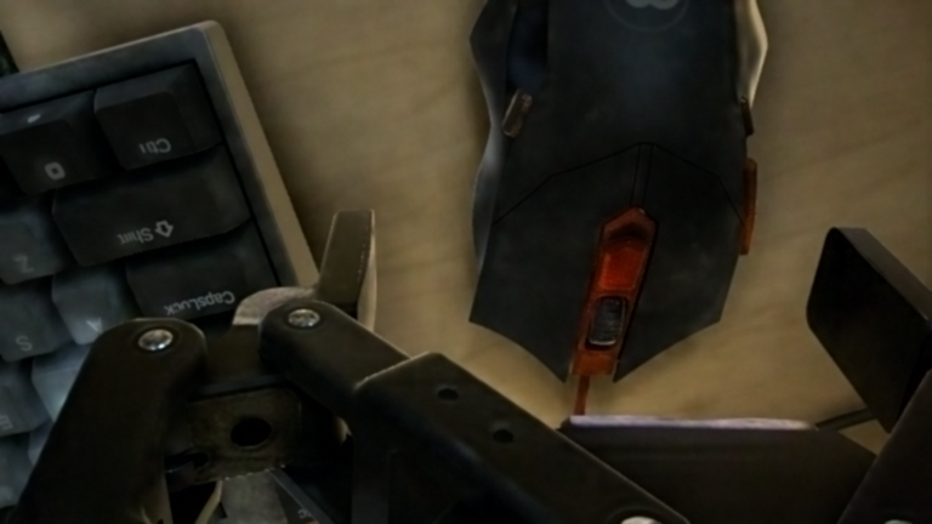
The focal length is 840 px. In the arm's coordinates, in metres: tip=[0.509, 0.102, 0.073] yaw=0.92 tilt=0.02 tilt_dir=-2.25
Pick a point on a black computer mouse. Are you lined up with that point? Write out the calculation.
Black computer mouse: pixel (642, 183)
Spot straight below the gripper: (581, 210)
Gap right in the picture ~ 0.012 m
Gap up in the picture ~ 0.008 m
Picture right, in the arm's axes = (cos(yaw), sin(yaw)) = (cos(0.92), sin(0.92)) = (0.606, 0.796)
Picture up, in the arm's axes = (-sin(yaw), cos(yaw)) = (-0.796, 0.606)
Move = gap right * picture right + gap up * picture up = 0.012 * (0.606, 0.796) + 0.008 * (-0.796, 0.606) = (0.001, 0.014) m
Goal = tip + move = (0.509, 0.102) + (0.001, 0.014) = (0.510, 0.116) m
Length of the move = sqrt(0.001**2 + 0.014**2) = 0.014 m
Lined up (within 0.02 m)? 0.014 < 0.02, so yes
